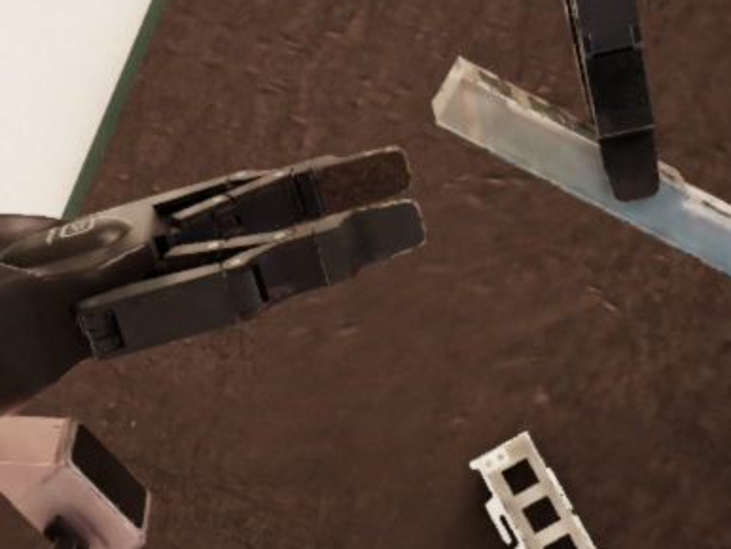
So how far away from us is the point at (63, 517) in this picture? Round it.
73cm
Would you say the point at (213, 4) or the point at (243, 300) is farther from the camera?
the point at (213, 4)
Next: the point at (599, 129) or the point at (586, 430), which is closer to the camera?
the point at (599, 129)
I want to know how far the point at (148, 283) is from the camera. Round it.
67cm
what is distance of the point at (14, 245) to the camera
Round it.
72cm
